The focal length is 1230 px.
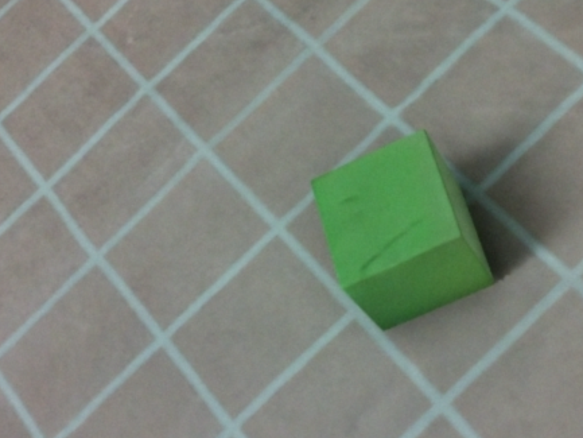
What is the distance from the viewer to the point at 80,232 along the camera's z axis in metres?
0.397

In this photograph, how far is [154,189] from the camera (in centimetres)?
39.1

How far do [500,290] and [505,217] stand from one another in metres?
0.022

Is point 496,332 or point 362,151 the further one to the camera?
point 362,151

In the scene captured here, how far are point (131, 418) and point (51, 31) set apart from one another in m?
0.155

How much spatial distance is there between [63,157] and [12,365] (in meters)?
0.073

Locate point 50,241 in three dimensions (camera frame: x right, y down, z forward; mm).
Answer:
(-77, 7, 402)

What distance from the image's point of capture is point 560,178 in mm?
336

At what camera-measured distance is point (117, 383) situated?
0.369 m

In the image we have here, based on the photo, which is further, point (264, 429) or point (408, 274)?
point (264, 429)

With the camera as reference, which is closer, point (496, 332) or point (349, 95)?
point (496, 332)

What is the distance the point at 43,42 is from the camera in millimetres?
444

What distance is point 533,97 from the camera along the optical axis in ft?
1.150

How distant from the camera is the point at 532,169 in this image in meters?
0.341

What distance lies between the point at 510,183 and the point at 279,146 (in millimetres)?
77

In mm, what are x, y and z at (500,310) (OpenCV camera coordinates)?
(56, 24, 327)

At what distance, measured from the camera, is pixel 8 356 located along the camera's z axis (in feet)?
1.277

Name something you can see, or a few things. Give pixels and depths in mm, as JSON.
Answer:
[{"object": "green cube", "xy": [372, 206], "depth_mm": 318}]
